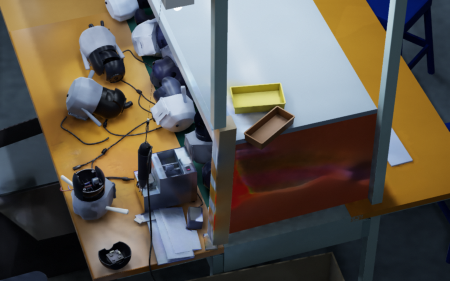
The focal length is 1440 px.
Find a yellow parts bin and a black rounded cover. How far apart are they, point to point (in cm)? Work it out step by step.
Yellow parts bin: at (249, 98), depth: about 441.8 cm
Black rounded cover: at (121, 249), depth: about 452.3 cm
Gap across the image: about 62.2 cm
Depth gap = 452.3 - 441.8 = 10.5 cm
Total distance = sqrt(gap across the image^2 + depth gap^2) = sqrt(62.2^2 + 10.5^2) = 63.1 cm
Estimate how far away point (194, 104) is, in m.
5.03
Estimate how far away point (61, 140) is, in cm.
491.1
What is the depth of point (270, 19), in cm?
469.9
